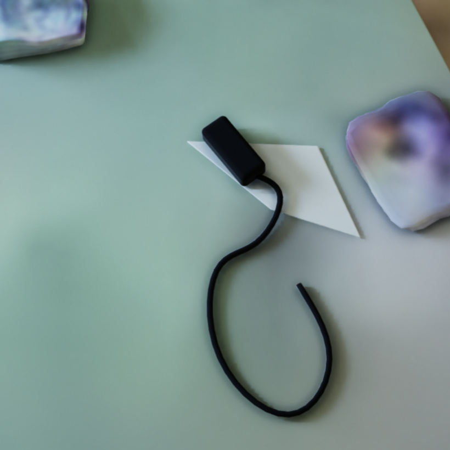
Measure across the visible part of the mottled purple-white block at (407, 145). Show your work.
Real size ≈ 13.1 cm
Edge pixels: (383, 106), (449, 215)
Size in pixels = √((449 - 383)² + (215 - 106)²) = 127 px
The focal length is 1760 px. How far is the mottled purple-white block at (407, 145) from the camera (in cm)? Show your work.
Distance = focal length × real size / size in pixels = 1760 × 13.1 / 127 = 181.5 cm
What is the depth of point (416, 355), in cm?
167.8
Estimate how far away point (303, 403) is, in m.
1.657
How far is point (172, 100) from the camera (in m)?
1.763
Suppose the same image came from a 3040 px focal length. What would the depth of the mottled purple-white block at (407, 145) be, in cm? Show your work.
Distance = focal length × real size / size in pixels = 3040 × 13.1 / 127 = 313.6 cm
